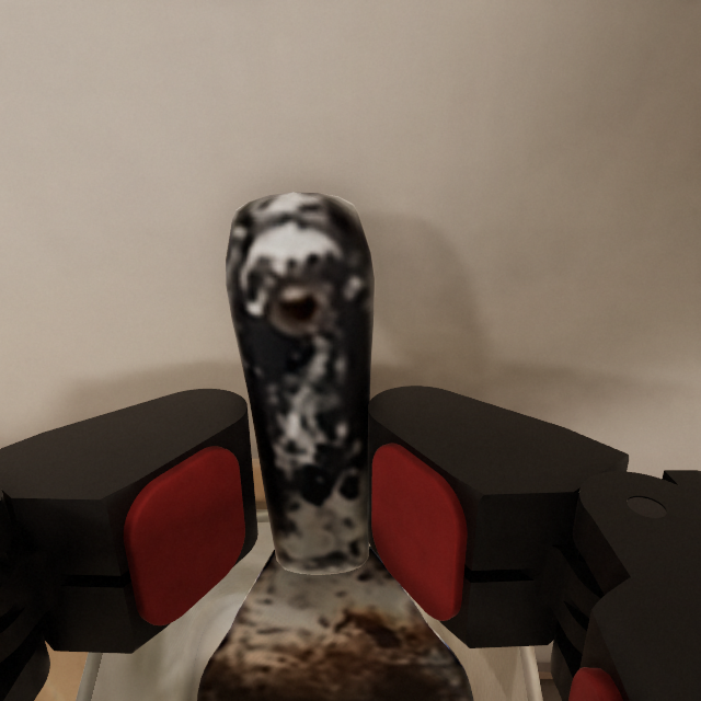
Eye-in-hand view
(1) what is distance of the spot at pixel x=635, y=658 to the camera
Solution: 64 millimetres.
(2) How far does the spot at pixel x=145, y=458 lie from the point of view of this shot?
Solution: 108 millimetres.
(3) What is the distance between the camera and the spot at pixel x=506, y=469?
Solution: Roughly 104 millimetres.
(4) Could you work out the distance between the spot at pixel x=429, y=479 and the spot at pixel x=635, y=658?
Solution: ~46 millimetres
(5) Next, the distance between the spot at pixel x=145, y=458 and the spot at pixel x=601, y=486.
Solution: That's roughly 88 millimetres.
(6) Compute the depth of the spot at pixel x=572, y=513 in camera coordinates.
Solution: I'd say 99 millimetres.
(7) Check: the spot at pixel x=601, y=486 nearer than 180 millimetres to camera? Yes or no?
Solution: yes
